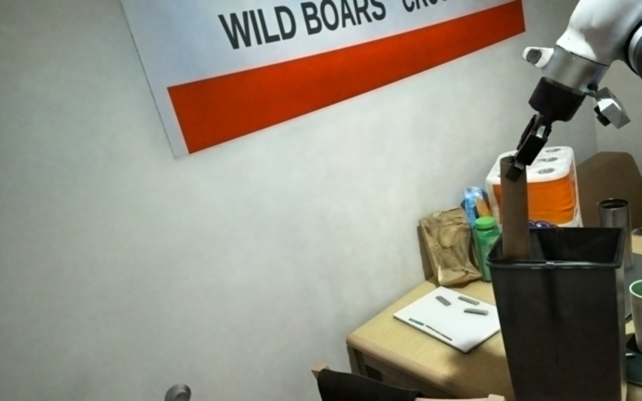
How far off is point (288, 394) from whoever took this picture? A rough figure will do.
about 1.4 metres
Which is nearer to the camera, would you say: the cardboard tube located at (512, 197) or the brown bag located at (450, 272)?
the cardboard tube
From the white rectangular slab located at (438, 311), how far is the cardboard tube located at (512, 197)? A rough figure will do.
about 0.7 metres
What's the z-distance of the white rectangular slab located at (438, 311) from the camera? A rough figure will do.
about 1.5 metres
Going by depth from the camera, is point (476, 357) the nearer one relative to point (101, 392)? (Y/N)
N
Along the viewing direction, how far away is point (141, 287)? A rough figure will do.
about 1.1 metres
